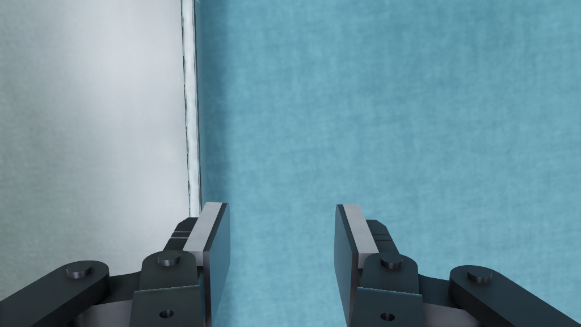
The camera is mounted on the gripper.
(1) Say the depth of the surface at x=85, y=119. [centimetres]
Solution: ~25.1 cm
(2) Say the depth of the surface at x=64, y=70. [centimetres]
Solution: ~24.4 cm
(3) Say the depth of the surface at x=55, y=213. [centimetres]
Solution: ~26.4 cm
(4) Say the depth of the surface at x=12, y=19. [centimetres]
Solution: ~23.7 cm
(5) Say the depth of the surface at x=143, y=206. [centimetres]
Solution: ~26.4 cm
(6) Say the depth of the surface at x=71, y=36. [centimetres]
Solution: ~24.0 cm
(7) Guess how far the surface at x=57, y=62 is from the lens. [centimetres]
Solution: ~24.3 cm
